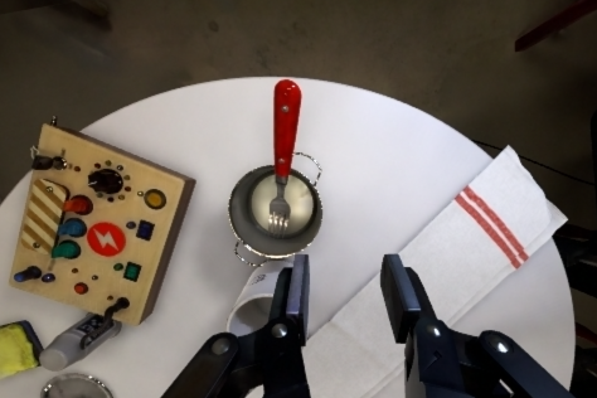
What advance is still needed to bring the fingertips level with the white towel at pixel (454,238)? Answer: Roughly 17.7 centimetres.
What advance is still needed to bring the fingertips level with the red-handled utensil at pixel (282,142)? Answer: Roughly 11.1 centimetres.
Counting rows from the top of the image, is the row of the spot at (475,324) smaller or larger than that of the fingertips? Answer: Larger.
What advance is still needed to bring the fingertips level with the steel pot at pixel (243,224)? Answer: Roughly 14.2 centimetres.
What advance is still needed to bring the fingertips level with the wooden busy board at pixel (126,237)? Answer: Roughly 13.6 centimetres.
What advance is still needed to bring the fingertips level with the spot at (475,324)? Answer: Roughly 13.6 centimetres.
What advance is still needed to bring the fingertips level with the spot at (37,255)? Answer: Roughly 12.4 centimetres.
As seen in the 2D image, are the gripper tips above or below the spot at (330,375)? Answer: Above.
